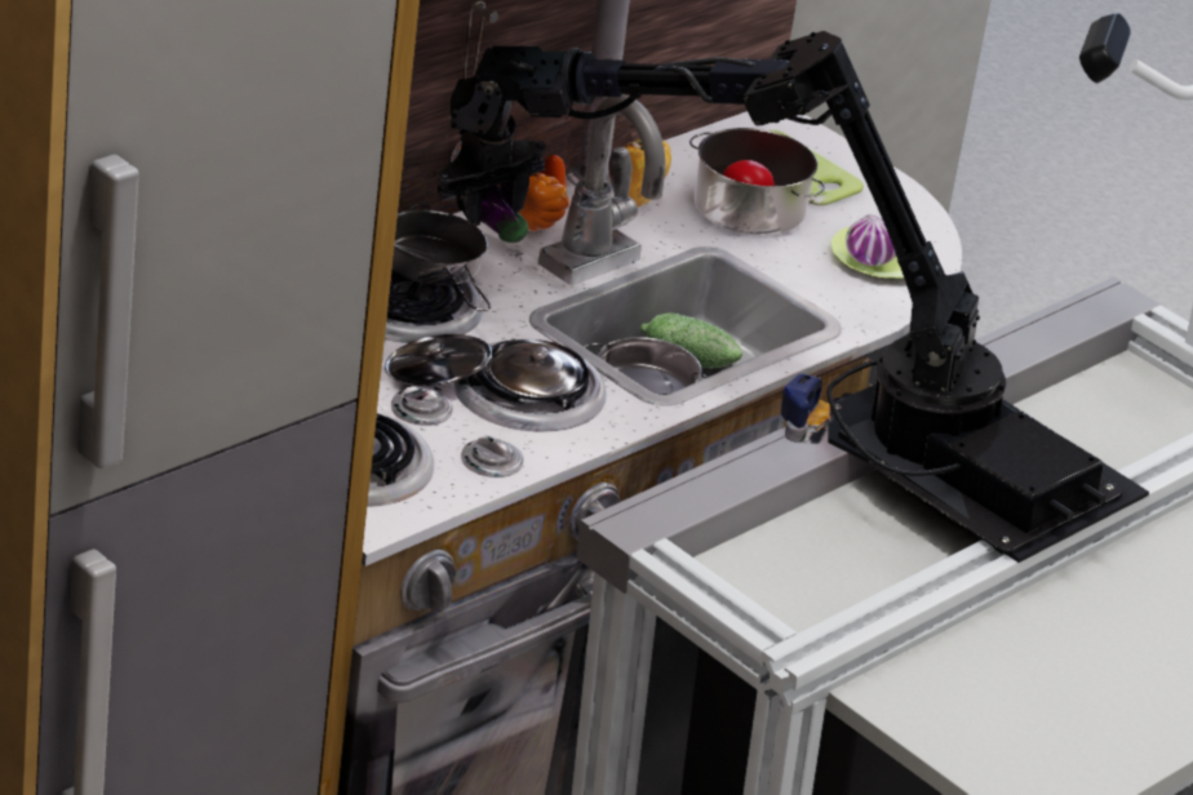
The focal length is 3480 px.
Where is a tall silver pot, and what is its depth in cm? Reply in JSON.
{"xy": [762, 204], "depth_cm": 325.7}
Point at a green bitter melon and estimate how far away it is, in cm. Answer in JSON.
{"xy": [704, 340], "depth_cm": 316.9}
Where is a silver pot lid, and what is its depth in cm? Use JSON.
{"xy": [536, 377], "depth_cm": 296.9}
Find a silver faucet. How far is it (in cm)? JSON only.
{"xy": [591, 236], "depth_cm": 316.7}
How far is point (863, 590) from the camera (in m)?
2.843
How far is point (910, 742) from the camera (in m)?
2.685
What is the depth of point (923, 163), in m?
3.906
